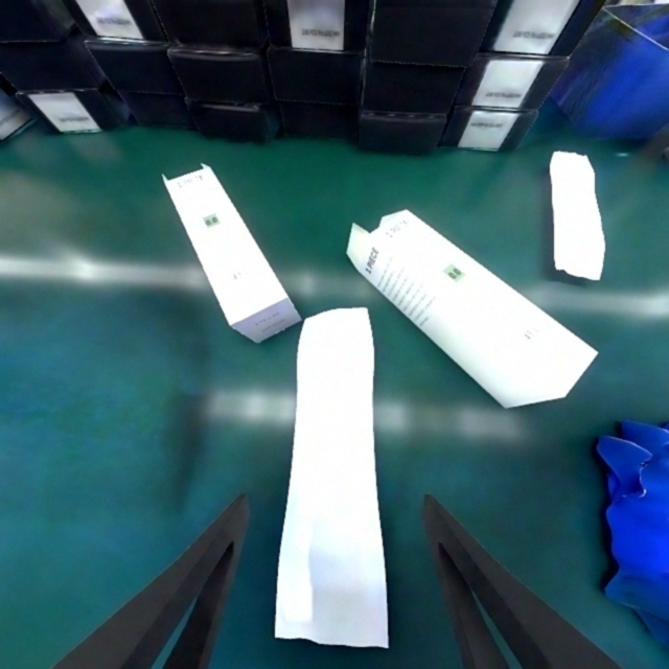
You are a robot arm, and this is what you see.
What's the length of the vector from the white packet @ (333, 601) to the point at (650, 184)?
It comes to 50.7 centimetres.
Estimate the distance from the camera to the white carton @ (475, 314).
The white carton @ (475, 314) sits about 14.3 centimetres away.
For this photo, is the point at (188, 509) or the white packet @ (333, 601) closer to the camera?
The white packet @ (333, 601) sits closer.
Range to the point at (183, 318)?
Roughly 18.7 centimetres.
